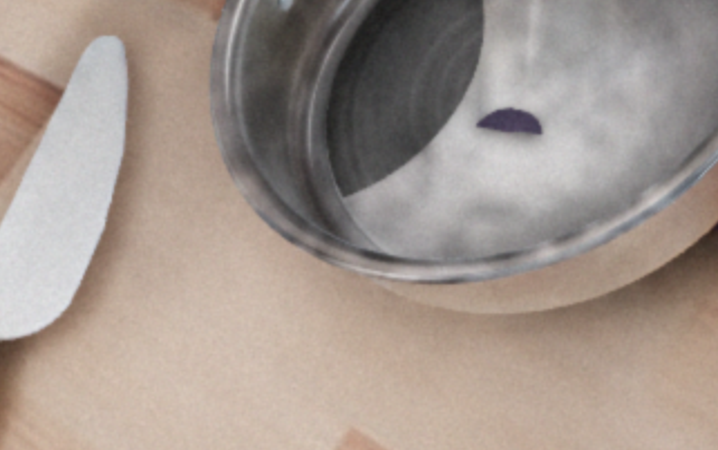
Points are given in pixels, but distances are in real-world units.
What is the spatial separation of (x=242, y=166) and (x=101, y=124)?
2.92 inches

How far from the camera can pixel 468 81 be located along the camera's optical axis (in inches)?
9.11

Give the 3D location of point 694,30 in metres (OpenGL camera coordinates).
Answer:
(0.056, 0.033, -0.217)

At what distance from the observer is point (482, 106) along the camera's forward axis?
0.228 metres

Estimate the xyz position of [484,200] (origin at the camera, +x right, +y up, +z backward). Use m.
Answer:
(0.021, 0.004, -0.219)

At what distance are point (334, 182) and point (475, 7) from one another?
0.043m

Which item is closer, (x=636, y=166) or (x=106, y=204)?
(x=636, y=166)

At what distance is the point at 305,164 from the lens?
0.235 m

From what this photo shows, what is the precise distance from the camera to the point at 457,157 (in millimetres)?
225

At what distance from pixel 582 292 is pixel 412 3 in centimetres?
7.5

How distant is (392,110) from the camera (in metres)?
0.235

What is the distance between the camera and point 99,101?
0.274 metres

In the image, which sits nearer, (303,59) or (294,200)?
(294,200)

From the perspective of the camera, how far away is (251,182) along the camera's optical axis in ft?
0.674

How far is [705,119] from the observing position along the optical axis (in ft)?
0.685

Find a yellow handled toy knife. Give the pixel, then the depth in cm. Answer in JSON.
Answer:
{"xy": [50, 204], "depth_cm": 26.4}
